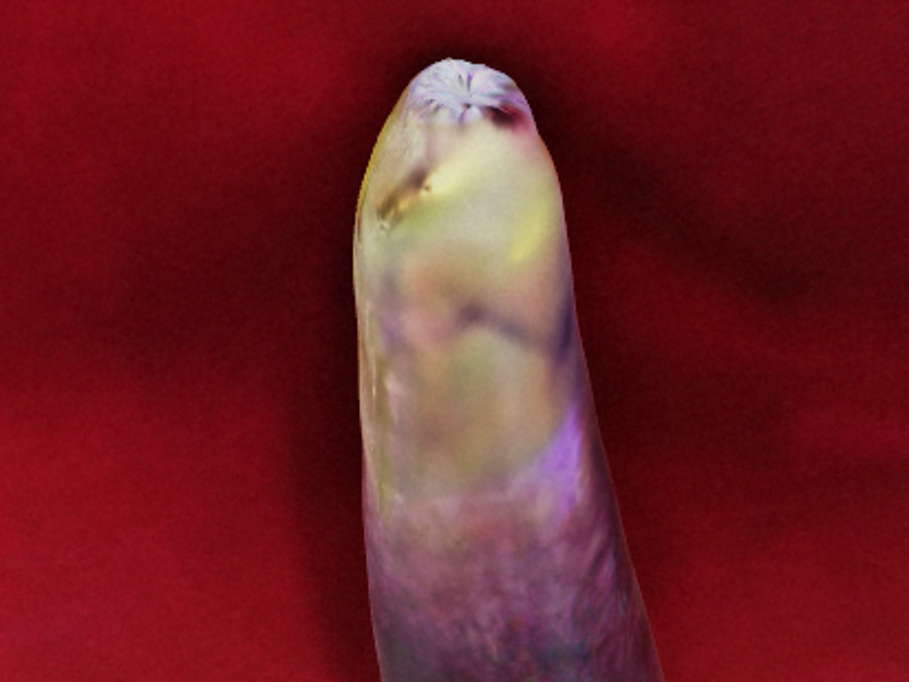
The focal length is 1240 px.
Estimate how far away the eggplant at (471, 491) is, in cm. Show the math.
True size ~ 3.3 cm
Edges: (364, 515), (608, 462)
Apparent size = sqrt((608 - 364)**2 + (515 - 462)**2) = 250 px
Distance = focal length * true size / apparent size = 1240 * 3.3 / 250 = 16.4 cm
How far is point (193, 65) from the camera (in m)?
0.158
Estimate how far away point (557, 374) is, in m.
0.149
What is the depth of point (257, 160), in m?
0.165
